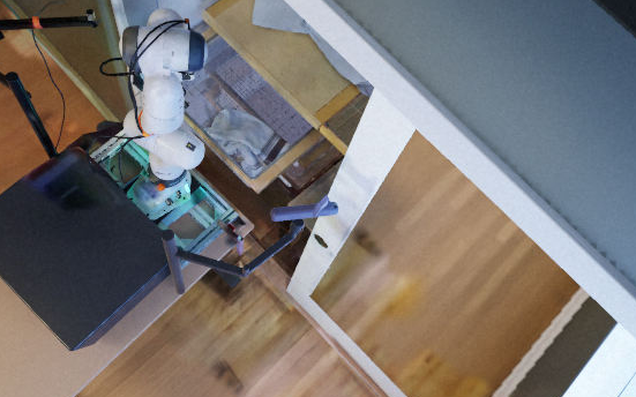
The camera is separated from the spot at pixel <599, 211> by 93 centimeters.
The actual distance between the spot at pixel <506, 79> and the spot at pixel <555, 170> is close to 16 centimeters.
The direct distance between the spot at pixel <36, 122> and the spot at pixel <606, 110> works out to 157 centimeters.
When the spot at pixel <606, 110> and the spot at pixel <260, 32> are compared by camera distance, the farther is the spot at pixel <260, 32>.
